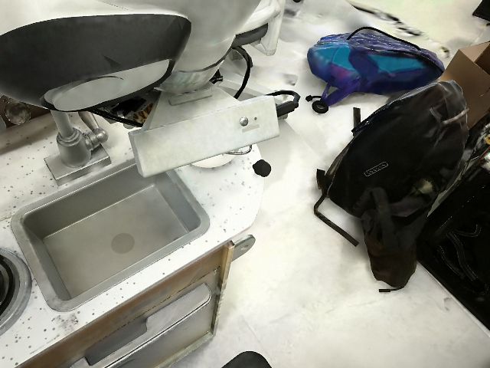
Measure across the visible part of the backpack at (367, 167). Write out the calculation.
True size: about 55.0 cm
Opposite edges: (314, 203), (465, 101)
Size in pixels = sqrt((465 - 314)^2 + (203 - 101)^2) = 182 px
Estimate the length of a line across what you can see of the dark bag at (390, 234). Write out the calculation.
True size: about 33.2 cm
Opposite edges: (375, 278), (413, 175)
Size in pixels = sqrt((413 - 375)^2 + (278 - 175)^2) = 110 px
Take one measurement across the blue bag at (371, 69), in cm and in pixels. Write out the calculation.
True size: about 29.0 cm
Opposite edges: (360, 27), (378, 95)
Size in pixels = sqrt((378 - 360)^2 + (95 - 27)^2) = 70 px
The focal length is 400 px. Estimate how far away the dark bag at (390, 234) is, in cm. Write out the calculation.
Depth = focal length * true size / size in pixels = 400 * 33.2 / 110 = 120.7 cm
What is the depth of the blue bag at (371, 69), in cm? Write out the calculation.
Depth = focal length * true size / size in pixels = 400 * 29.0 / 70 = 165.7 cm
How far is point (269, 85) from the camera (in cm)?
167.9
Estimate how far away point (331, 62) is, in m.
1.479
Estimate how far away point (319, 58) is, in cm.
147.8
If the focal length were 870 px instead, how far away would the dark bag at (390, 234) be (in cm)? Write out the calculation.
Depth = focal length * true size / size in pixels = 870 * 33.2 / 110 = 262.6 cm
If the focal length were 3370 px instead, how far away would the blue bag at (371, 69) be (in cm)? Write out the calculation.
Depth = focal length * true size / size in pixels = 3370 * 29.0 / 70 = 1396.1 cm
